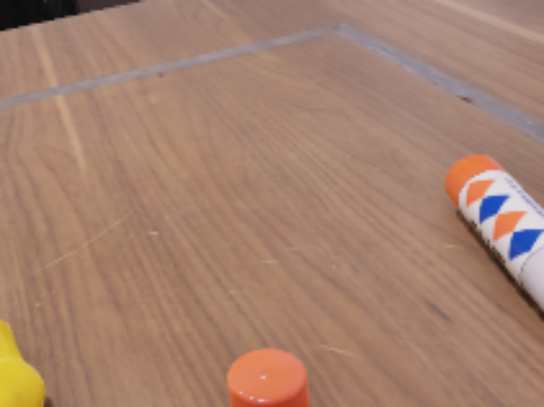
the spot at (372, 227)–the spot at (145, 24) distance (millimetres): 423
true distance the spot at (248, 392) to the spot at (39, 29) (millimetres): 592
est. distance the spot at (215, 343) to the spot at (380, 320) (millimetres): 68
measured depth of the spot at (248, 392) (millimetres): 243
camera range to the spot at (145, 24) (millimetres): 710
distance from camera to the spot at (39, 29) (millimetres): 734
